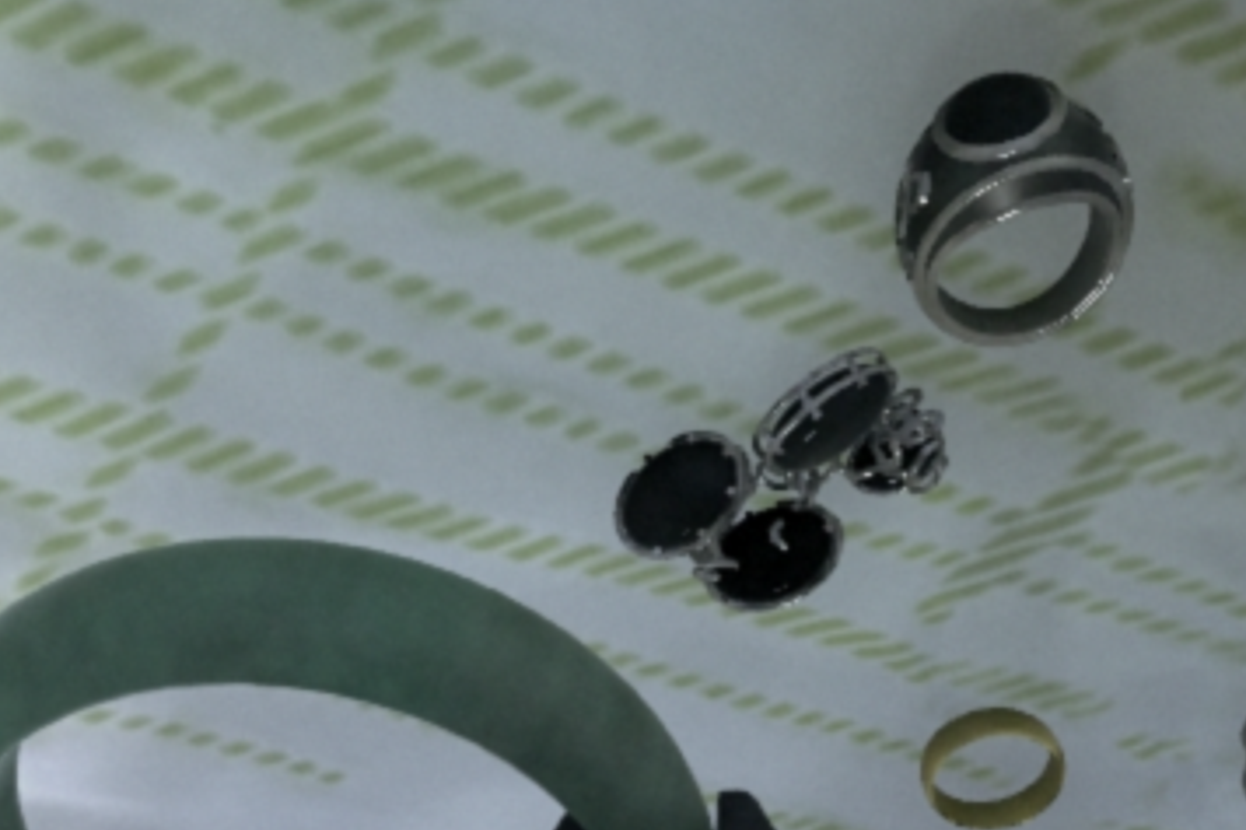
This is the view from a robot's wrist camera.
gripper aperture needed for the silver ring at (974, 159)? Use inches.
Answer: Probably around 1.1 in.
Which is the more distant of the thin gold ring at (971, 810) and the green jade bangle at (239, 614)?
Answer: It's the thin gold ring.
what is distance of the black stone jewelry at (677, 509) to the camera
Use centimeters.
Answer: I'd say 14.7 cm.
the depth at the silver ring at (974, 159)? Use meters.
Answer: I'd say 0.117 m.
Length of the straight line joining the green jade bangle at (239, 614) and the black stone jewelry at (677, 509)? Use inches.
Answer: It comes to 2.9 in.
